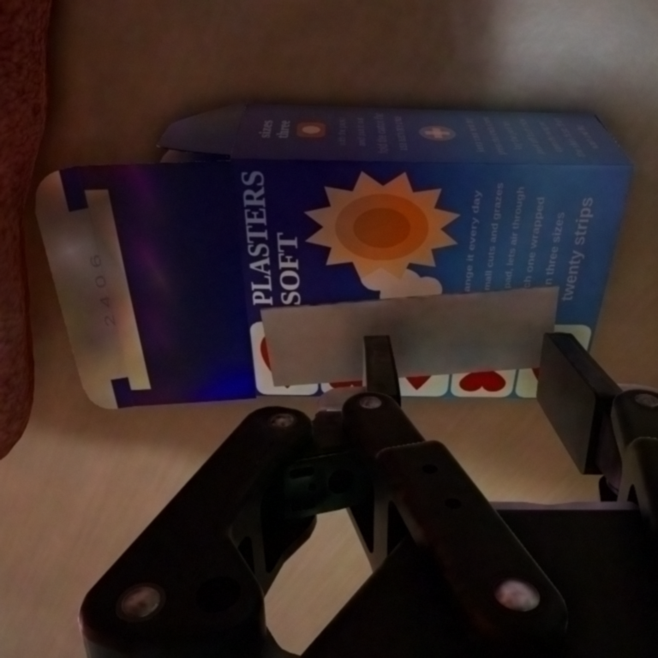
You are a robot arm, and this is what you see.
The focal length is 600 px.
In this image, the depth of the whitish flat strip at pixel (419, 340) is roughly 0.175 meters.
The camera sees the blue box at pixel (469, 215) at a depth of 0.157 meters.
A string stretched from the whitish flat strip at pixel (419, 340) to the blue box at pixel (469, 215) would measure 0.039 meters.
